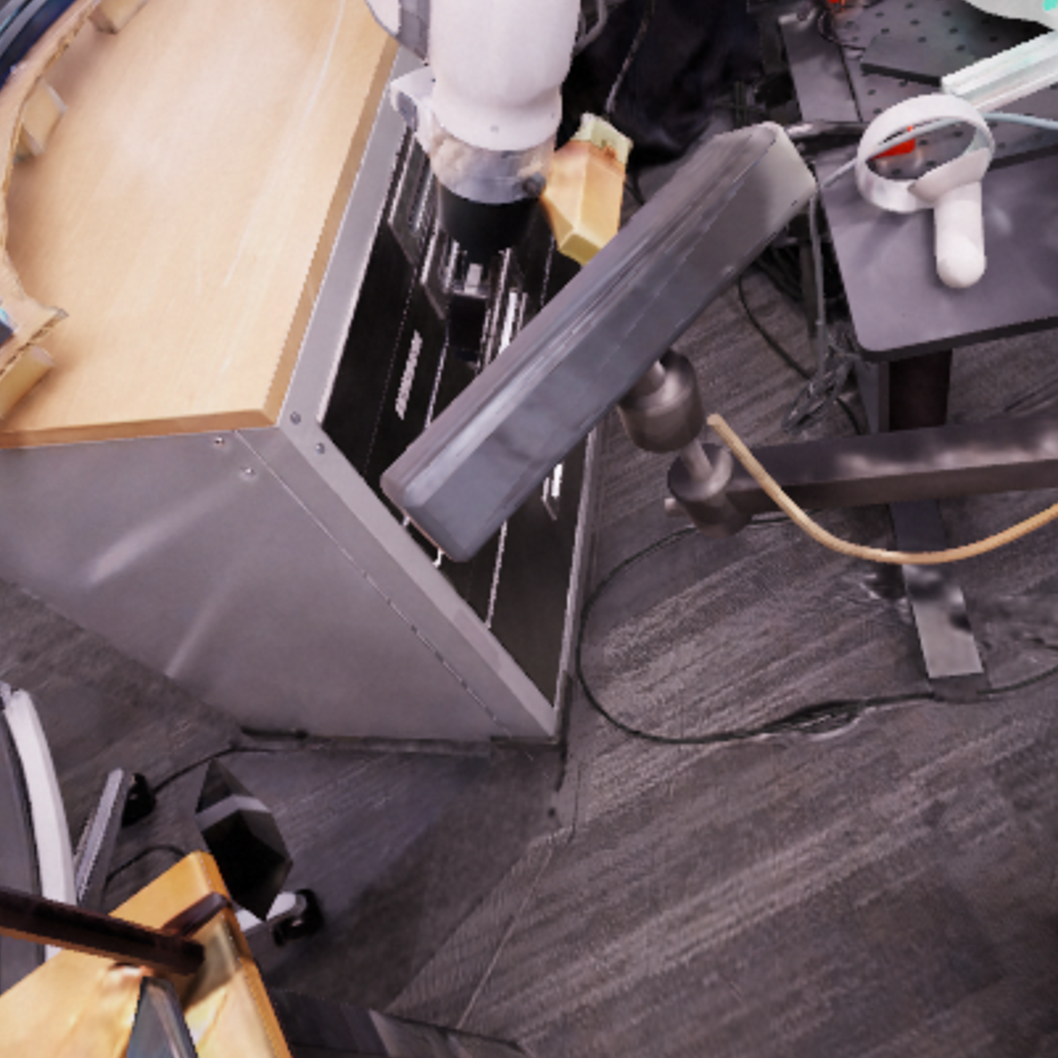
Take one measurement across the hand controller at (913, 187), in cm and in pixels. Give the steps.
Real size ≈ 8.7 cm
Edge pixels: (857, 183), (981, 193)
Apparent size = √((981 - 857)² + (193 - 183)²) = 124 px
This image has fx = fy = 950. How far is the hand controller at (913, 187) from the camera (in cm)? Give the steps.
Depth = focal length · real size / apparent size = 950 · 8.7 / 124 = 66.7 cm
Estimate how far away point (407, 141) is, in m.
0.871
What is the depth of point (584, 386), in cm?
29.1
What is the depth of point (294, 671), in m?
1.111
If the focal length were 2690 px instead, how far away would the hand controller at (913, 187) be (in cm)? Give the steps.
Depth = focal length · real size / apparent size = 2690 · 8.7 / 124 = 188.7 cm
